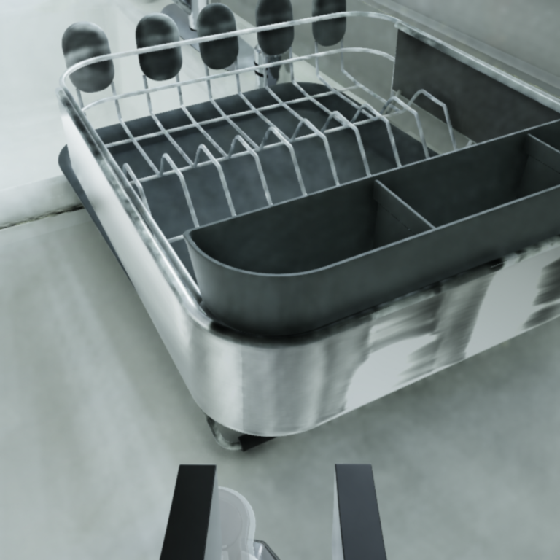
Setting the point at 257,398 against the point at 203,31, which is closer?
the point at 257,398

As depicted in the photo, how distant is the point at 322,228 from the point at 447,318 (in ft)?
0.252

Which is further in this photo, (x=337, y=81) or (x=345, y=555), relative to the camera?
(x=337, y=81)

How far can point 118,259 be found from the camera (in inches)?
17.00

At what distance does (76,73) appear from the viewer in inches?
20.72

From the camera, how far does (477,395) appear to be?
1.284ft

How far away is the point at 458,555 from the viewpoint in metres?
0.314

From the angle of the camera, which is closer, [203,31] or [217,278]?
[217,278]

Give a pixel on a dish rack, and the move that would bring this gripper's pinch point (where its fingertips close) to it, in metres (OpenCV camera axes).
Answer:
(284, 240), offset (0.003, -0.061, 0.178)

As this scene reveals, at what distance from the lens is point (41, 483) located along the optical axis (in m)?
0.345

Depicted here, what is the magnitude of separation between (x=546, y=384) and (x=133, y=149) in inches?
16.22

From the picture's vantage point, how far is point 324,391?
11.51 inches

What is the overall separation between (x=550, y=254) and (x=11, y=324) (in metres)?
0.356

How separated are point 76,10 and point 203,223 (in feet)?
2.217

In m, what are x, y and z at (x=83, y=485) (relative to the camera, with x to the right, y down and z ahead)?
(-0.110, 0.115, 0.344)

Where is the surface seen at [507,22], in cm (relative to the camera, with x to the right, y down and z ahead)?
(20.2, -22.9, 54.7)

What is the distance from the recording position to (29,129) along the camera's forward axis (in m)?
1.024

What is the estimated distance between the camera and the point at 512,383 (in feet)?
1.309
